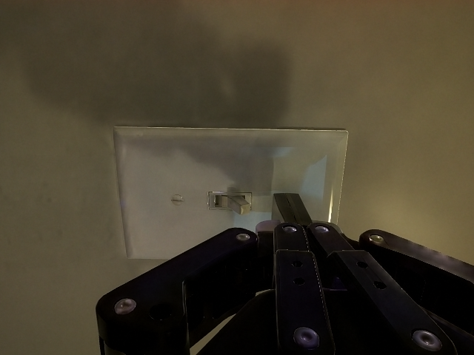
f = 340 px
my fingertips and the light switch toggle, less than 0.052 m apart? Return JSON. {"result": true}
Where's the spot at pixel <329, 132> relative to the claw, left or right? Return JSON. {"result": "right"}
Would lining up on the spot at pixel <92, 7> mean heading right? Return JSON. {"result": false}
How far from the tips of my gripper is the spot at pixel <264, 154>? Answer in metres. Return JSON. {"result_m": 0.033}
How far past the fingertips, in the pointing direction, is the spot at pixel <329, 132>? Answer in metres. Return JSON. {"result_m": 0.021}
